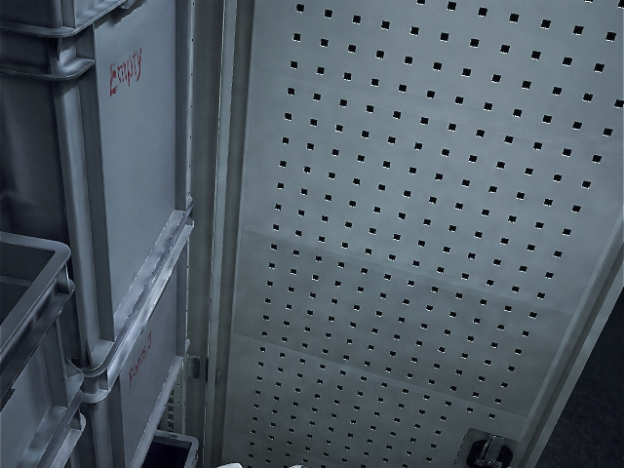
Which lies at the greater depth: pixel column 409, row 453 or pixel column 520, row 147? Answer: pixel column 409, row 453
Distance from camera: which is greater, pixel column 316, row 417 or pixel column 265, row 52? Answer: pixel column 316, row 417
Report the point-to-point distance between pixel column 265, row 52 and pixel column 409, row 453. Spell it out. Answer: seven hundred ninety-five millimetres
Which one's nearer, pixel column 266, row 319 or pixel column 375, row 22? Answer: pixel column 375, row 22
